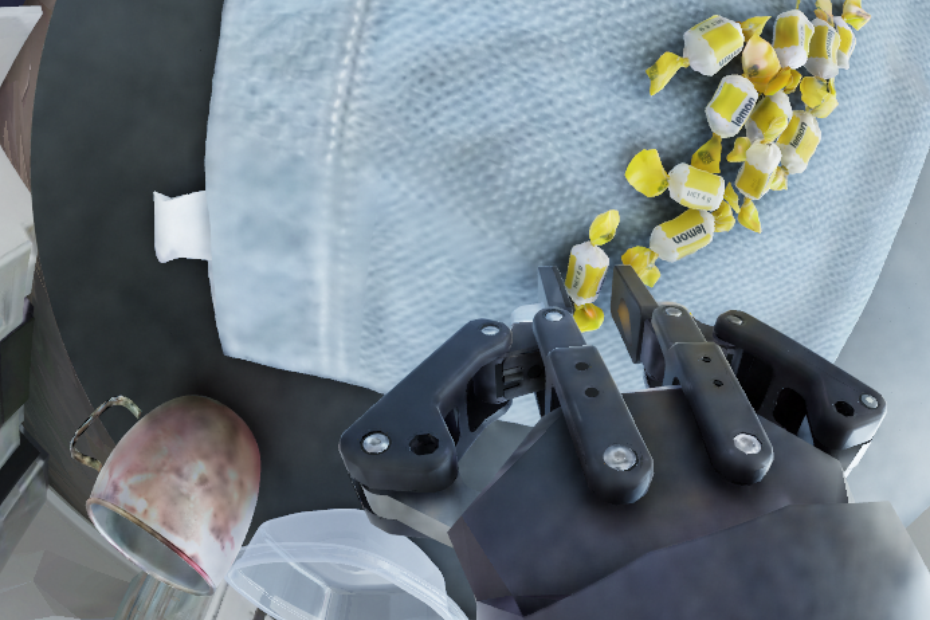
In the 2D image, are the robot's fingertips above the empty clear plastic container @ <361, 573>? yes
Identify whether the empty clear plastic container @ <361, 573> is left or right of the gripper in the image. left
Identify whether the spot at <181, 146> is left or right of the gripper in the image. left
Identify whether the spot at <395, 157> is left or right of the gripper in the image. left
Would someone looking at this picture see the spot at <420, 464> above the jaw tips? no
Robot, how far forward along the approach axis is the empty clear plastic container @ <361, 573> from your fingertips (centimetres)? 1.0
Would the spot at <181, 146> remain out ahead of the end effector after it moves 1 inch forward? no
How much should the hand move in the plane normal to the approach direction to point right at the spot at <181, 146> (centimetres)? 17.5 to the left and 6.5 up
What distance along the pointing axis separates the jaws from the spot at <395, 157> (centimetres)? 0.8
